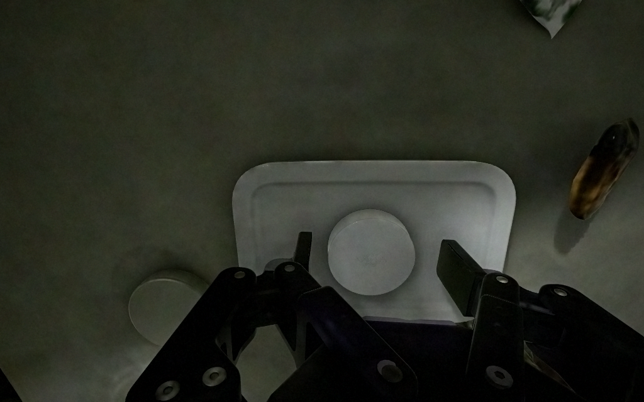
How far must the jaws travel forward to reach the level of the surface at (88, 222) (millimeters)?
41 mm
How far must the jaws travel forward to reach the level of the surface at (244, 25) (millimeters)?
41 mm
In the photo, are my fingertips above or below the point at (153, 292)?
Above
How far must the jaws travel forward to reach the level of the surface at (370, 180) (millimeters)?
7 mm
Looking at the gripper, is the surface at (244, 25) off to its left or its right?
Left
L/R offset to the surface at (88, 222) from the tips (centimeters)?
19.9 cm left
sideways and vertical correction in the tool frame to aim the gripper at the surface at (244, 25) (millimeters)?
75 mm left, 119 mm up
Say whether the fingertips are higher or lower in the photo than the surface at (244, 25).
Lower
